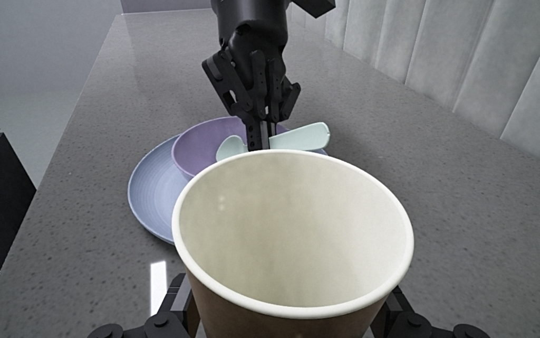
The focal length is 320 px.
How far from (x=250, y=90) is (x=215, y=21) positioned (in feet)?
3.152

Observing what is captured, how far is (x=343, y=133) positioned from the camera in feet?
1.595

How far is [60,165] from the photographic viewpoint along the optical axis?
1.383ft

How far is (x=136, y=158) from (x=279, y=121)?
21.9cm

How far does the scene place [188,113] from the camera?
545 millimetres

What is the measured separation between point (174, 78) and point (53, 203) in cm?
39.7

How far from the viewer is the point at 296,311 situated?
0.278 feet

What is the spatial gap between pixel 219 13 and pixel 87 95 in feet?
1.356

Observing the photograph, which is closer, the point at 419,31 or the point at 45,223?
the point at 45,223

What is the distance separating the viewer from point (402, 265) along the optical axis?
100 millimetres

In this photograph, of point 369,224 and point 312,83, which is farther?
point 312,83

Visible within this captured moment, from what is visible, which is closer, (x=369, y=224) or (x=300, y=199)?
(x=369, y=224)

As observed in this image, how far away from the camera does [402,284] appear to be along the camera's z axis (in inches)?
10.77

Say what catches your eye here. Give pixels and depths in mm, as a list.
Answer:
- light green spoon [315,135]: 281 mm
- paper cup [253,237]: 177 mm

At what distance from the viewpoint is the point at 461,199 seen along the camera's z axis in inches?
14.23

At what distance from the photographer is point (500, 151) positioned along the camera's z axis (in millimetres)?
442

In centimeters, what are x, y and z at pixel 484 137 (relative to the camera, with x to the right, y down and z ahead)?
(32.4, -4.8, 47.4)

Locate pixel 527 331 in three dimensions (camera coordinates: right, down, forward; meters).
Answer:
(0.196, 0.124, 0.240)
